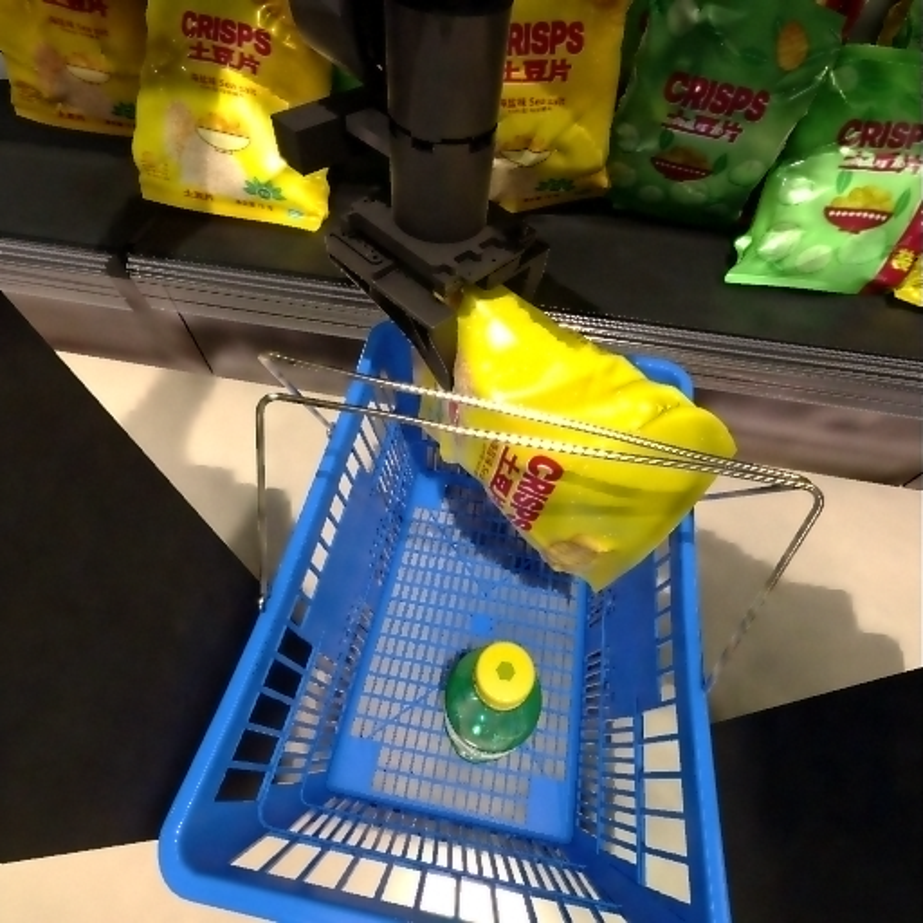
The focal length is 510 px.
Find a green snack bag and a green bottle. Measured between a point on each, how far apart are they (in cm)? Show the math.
Green snack bag: at (732, 85), depth ≈ 40.2 cm
Green bottle: at (503, 682), depth ≈ 25.4 cm
Offset across the image ≈ 44.9 cm
Depth offset = 40.2 - 25.4 = 14.8 cm
Distance = √(offset across the image² + depth offset²) = √(44.9² + 14.8²) = 47.3 cm
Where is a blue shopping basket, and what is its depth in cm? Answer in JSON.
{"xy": [213, 839], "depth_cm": 27.5}
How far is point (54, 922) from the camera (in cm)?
37.9
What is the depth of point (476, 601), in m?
0.51
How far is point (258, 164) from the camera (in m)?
0.48
